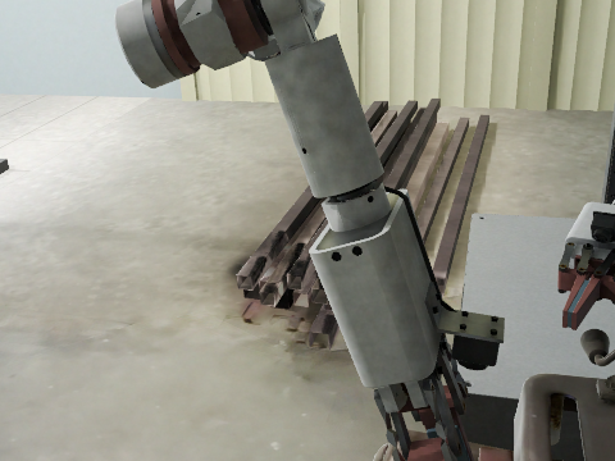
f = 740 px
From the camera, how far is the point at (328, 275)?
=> 37.3 cm
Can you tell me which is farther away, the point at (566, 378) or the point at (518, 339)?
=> the point at (518, 339)
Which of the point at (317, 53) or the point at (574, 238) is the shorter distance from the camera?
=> the point at (317, 53)
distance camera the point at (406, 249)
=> 39.1 cm
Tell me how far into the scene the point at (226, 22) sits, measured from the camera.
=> 35.8 cm
